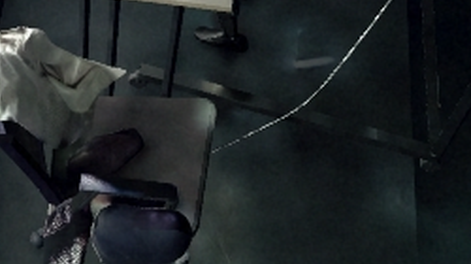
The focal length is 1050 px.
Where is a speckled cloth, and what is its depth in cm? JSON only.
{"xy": [63, 259], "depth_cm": 287.3}
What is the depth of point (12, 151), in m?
2.750
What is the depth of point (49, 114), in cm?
296.6
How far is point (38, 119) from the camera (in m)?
2.909
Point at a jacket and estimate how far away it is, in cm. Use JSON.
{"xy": [48, 97], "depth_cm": 297.0}
